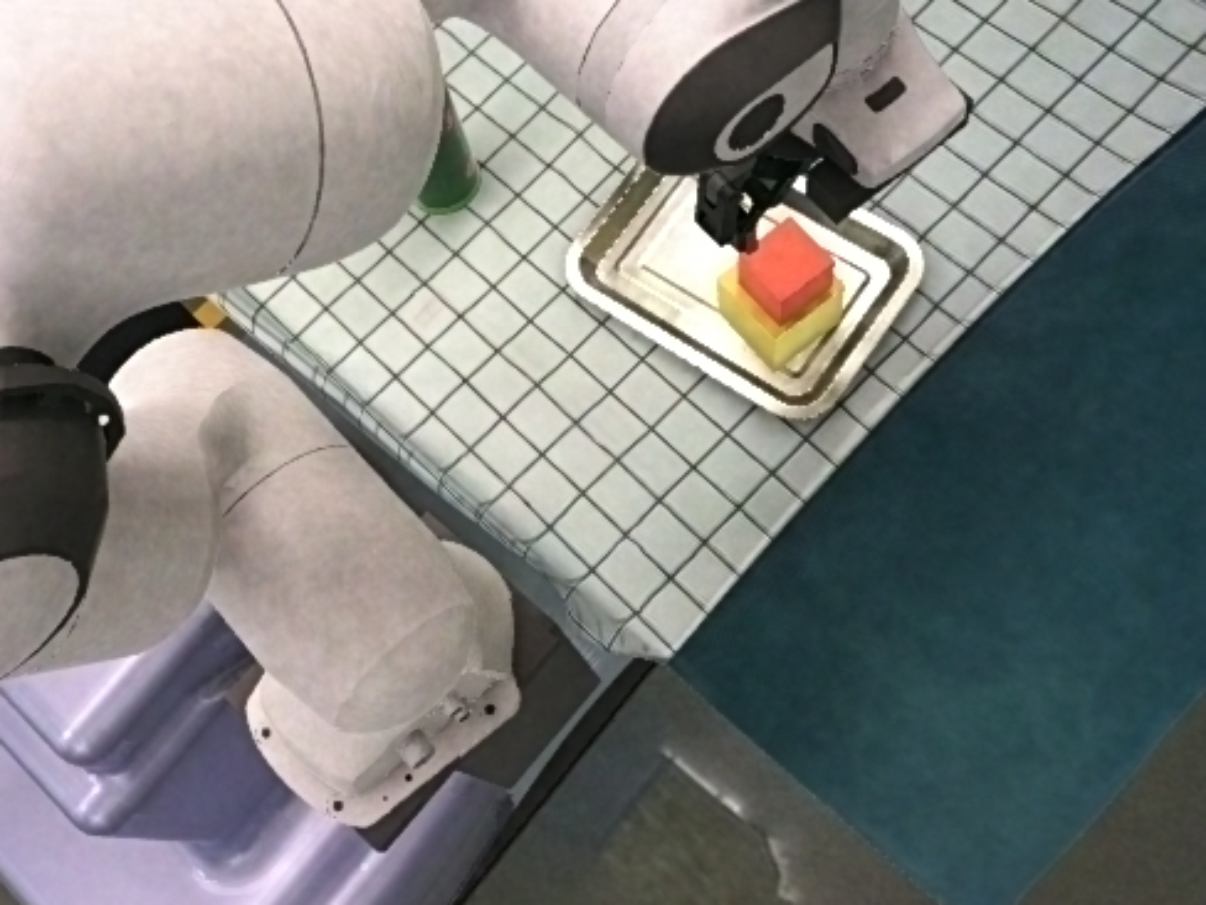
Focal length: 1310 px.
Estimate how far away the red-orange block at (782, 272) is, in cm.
99.0
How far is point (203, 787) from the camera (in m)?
1.185
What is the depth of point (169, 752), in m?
1.094
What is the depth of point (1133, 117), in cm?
105.8
